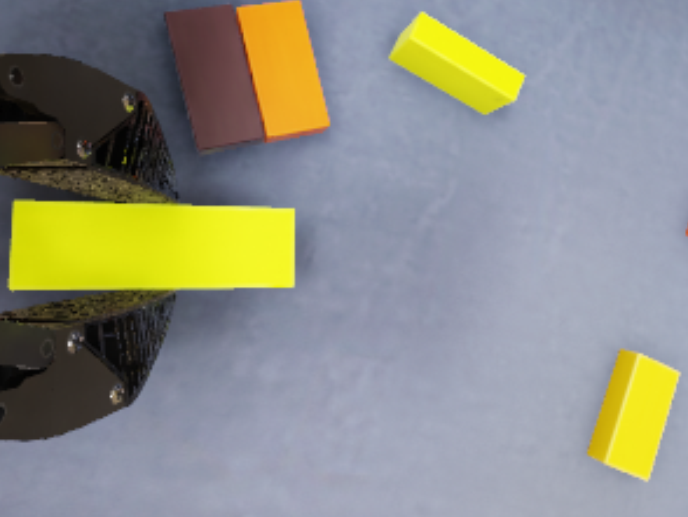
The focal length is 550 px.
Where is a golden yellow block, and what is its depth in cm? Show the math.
Location: (614, 445)
Edge pixels: (617, 467), (651, 358)
Size in the image = sqrt((651 - 617)^2 + (467 - 358)^2) = 114 px
Physical size: about 5.7 cm
Depth = focal length * physical size / size in the image = 550 * 5.7 / 114 = 27.5 cm
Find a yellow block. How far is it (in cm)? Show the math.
Location: (490, 90)
Edge pixels: (401, 33), (514, 99)
Size in the image = sqrt((514 - 401)^2 + (99 - 33)^2) = 131 px
Physical size: about 6.0 cm
Depth = focal length * physical size / size in the image = 550 * 6.0 / 131 = 25.2 cm
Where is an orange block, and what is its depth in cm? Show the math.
Location: (293, 78)
Edge pixels: (267, 4), (298, 137)
Size in the image = sqrt((298 - 267)^2 + (137 - 4)^2) = 137 px
Physical size: about 5.9 cm
Depth = focal length * physical size / size in the image = 550 * 5.9 / 137 = 23.7 cm
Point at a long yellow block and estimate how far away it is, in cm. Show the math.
Location: (118, 242)
Edge pixels: (152, 204), (152, 287)
Size in the image = 287 - 204 = 83 px
Physical size: about 2.8 cm
Depth = focal length * physical size / size in the image = 550 * 2.8 / 83 = 18.6 cm
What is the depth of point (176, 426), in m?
0.229
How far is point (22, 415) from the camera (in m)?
0.108
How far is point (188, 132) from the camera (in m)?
0.239
